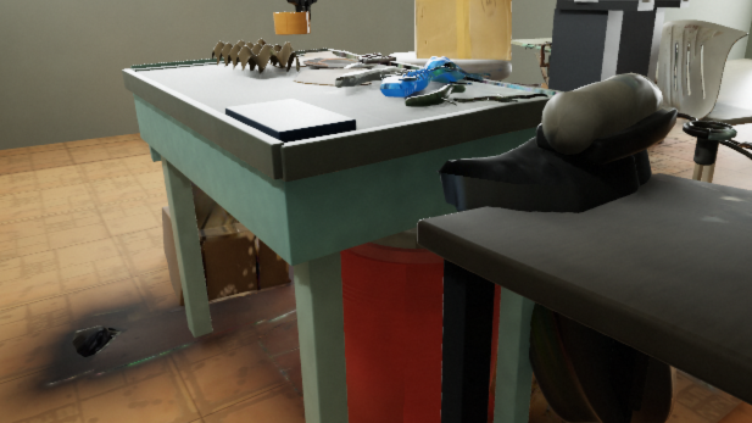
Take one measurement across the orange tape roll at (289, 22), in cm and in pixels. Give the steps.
Physical size ≈ 7.7 cm
Edges: (274, 23), (309, 23)
Size in the image = 309 − 274 = 35 px
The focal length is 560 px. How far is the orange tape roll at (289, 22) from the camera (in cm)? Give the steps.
Depth = focal length × physical size ÷ size in the image = 560 × 7.7 ÷ 35 = 123.2 cm
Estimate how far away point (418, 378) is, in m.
0.996
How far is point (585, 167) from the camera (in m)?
0.645
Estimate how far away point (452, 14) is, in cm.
178.3
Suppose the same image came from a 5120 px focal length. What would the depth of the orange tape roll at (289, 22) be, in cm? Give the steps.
Depth = focal length × physical size ÷ size in the image = 5120 × 7.7 ÷ 35 = 1126.4 cm
